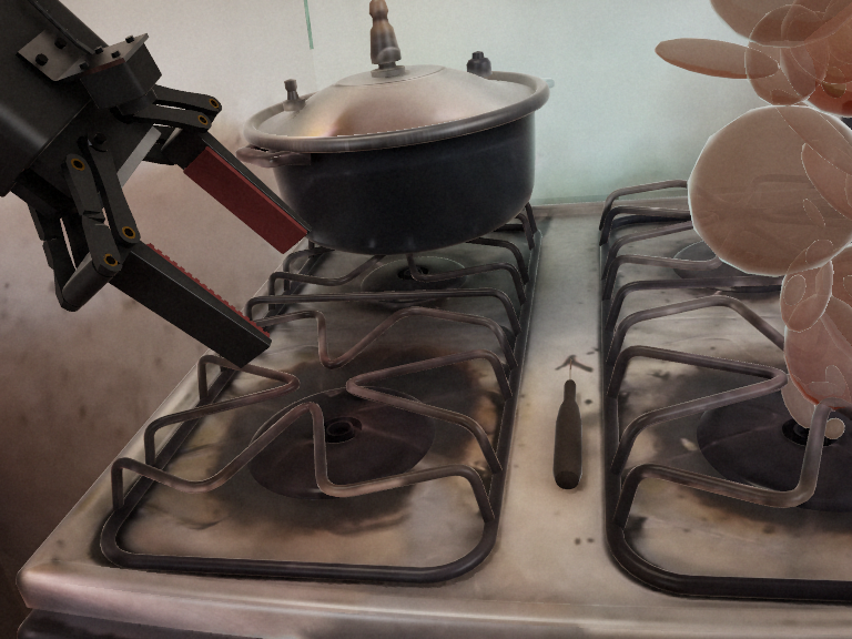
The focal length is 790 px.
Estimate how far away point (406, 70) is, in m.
0.65
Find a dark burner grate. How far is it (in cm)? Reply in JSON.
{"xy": [489, 509], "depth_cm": 38.2}
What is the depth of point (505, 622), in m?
0.33
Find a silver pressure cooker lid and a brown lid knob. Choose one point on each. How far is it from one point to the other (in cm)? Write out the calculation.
Silver pressure cooker lid: at (425, 111), depth ≈ 57.3 cm
Brown lid knob: at (383, 31), depth ≈ 61.5 cm
Offset in the image plane ≈ 8.0 cm
Depth offset = 61.5 − 57.3 = 4.2 cm
Total distance = √(offset in the image plane² + depth offset²) = √(8.0² + 4.2²) = 9.0 cm
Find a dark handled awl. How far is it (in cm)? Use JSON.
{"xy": [568, 415], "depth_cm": 44.4}
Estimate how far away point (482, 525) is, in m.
0.39
